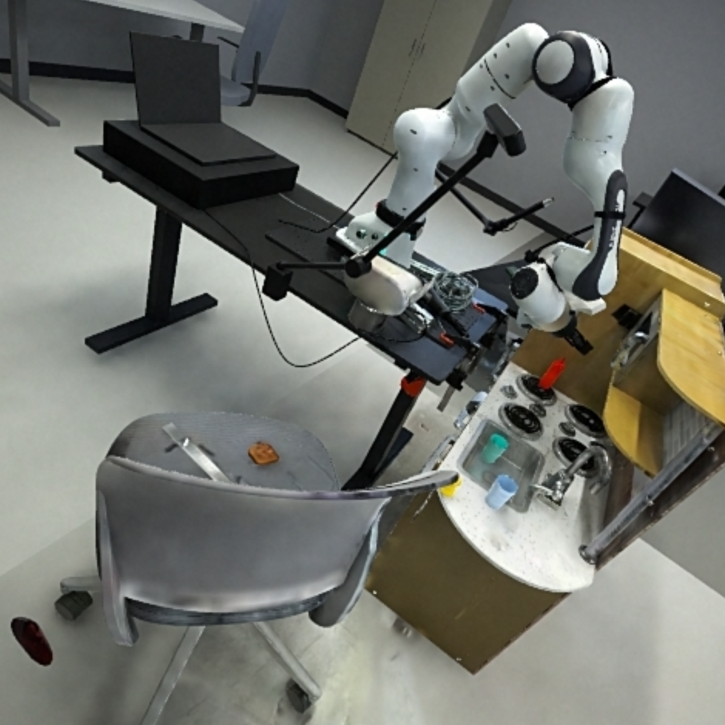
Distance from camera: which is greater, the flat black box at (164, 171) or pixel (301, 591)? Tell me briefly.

Looks like the flat black box at (164, 171).

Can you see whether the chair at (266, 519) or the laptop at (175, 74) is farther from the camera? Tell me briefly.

The laptop lies farther out.

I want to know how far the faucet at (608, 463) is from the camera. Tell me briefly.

It's about 105cm away.

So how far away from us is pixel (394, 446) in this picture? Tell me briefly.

Pixel (394, 446) sits about 188cm away.

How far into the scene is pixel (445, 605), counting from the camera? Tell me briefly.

It's roughly 134cm from the lens.

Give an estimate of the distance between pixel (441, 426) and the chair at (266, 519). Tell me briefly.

roughly 153cm

